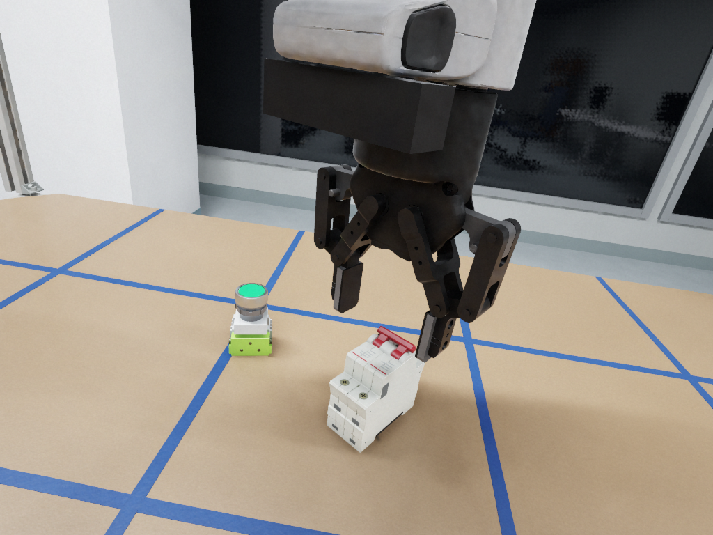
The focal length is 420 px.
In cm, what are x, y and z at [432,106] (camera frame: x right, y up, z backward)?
(2.9, 6.2, -16.0)

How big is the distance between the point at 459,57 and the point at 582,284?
0.556m

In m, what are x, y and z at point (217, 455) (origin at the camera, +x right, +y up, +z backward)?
(-0.099, -0.134, -0.296)

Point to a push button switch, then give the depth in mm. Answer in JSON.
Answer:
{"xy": [257, 320], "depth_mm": 384}

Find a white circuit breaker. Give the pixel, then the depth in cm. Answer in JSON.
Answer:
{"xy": [386, 383], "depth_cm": 29.8}

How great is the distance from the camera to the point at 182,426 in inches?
12.37

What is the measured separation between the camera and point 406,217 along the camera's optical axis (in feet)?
0.784

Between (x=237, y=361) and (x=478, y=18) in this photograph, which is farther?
(x=237, y=361)

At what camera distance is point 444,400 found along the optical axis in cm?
37.3

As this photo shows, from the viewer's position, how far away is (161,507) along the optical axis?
25.9 centimetres

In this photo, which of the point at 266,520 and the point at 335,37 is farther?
the point at 266,520

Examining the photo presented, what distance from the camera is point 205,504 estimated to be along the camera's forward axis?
264mm

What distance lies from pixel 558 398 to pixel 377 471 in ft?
0.662

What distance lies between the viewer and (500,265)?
0.759ft

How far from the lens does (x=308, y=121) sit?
7.48 inches

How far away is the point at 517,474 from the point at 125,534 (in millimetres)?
265

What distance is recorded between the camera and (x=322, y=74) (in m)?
0.177

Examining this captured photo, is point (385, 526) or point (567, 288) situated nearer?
point (385, 526)

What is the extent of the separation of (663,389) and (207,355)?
1.501 ft
